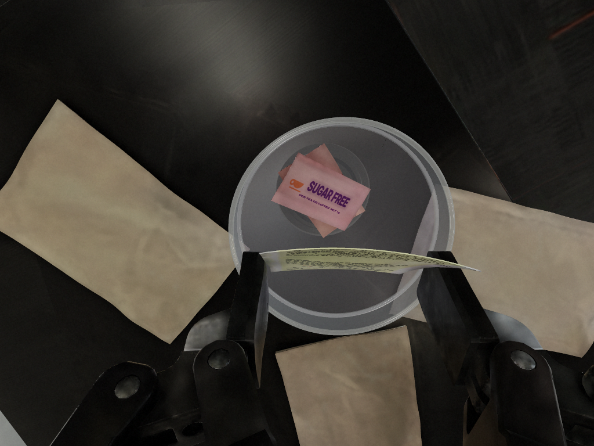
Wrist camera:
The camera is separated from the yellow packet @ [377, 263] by 10.7 centimeters.
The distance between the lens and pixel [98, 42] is 22.3 centimeters.
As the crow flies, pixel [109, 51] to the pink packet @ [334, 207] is 17.9 centimeters.
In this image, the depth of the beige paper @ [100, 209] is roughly 24.9 centimeters.
